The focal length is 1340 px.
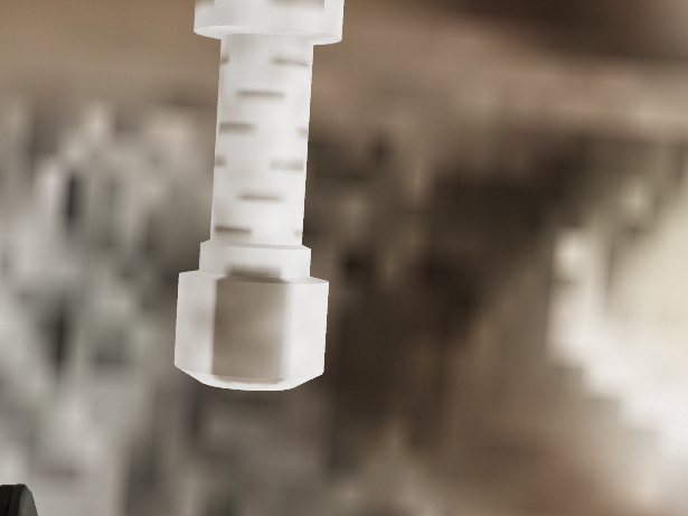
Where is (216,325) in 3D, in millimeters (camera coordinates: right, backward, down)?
(-15, -161, 8)

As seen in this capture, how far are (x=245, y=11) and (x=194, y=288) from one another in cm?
3.4

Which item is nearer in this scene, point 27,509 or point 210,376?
point 27,509

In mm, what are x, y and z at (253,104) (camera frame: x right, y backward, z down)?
(-11, -163, -19)

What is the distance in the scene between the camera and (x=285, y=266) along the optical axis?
164 millimetres

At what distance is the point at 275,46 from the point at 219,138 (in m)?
0.013

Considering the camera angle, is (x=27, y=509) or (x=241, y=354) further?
(x=241, y=354)

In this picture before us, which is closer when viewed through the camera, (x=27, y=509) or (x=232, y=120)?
(x=27, y=509)

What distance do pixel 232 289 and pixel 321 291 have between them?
0.040 ft

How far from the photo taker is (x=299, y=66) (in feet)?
0.540

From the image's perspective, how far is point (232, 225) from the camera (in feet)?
0.539

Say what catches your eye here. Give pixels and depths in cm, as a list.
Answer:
- white cylinder (255,277): 16.3 cm

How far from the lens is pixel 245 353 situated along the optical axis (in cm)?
16.1

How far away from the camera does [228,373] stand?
6.33 inches

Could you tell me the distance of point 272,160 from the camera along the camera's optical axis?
6.44 inches

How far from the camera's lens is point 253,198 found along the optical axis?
163 millimetres

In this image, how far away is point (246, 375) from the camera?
0.161 meters
